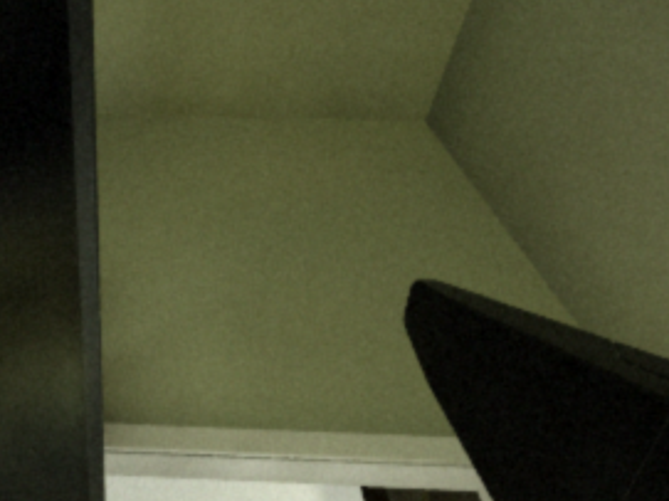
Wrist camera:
From the viewpoint of this photo, the spot at pixel (292, 428) is one hundred eighteen centimetres away.
The spot at pixel (6, 20) lies at roughly sixteen centimetres from the camera.
Seen from the camera, the spot at pixel (662, 13) lies further off than the spot at pixel (299, 359) by about twenty-three centimetres.
